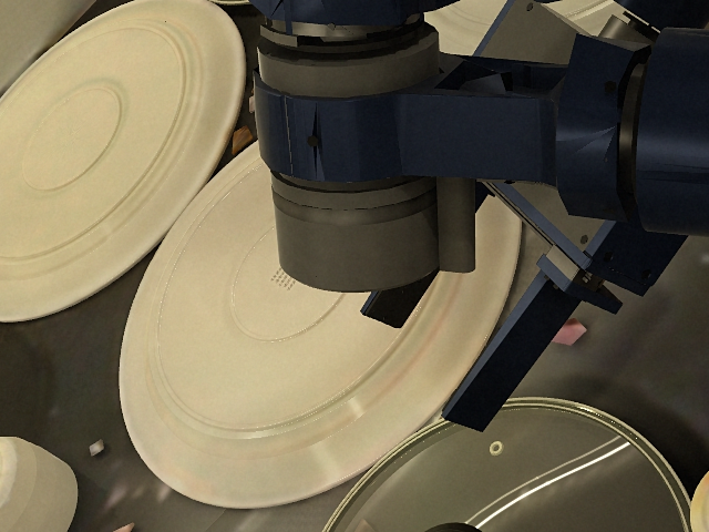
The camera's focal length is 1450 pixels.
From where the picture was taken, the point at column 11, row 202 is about 113.2cm away.
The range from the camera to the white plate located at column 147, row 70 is 112.5cm.
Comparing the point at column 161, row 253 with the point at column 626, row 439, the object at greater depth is the point at column 161, row 253.
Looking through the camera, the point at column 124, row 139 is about 109.2cm away.
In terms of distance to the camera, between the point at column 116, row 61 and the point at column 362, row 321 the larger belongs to the point at column 116, row 61.
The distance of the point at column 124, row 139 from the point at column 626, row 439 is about 51.7cm.
